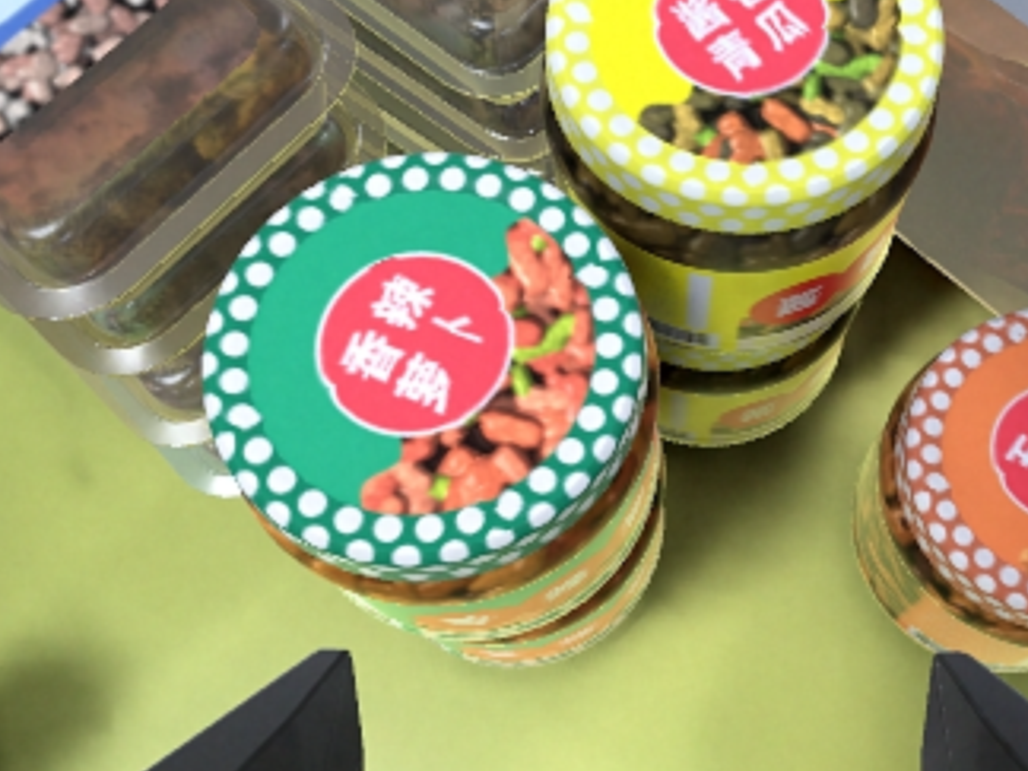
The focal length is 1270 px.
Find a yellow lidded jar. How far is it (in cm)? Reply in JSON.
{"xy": [775, 103], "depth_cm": 29.9}
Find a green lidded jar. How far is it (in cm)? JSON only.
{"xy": [588, 553], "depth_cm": 30.4}
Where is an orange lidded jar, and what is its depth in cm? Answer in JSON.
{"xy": [985, 639], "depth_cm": 39.5}
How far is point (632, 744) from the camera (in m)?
0.44
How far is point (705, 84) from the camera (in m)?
0.30
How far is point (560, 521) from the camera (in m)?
0.27
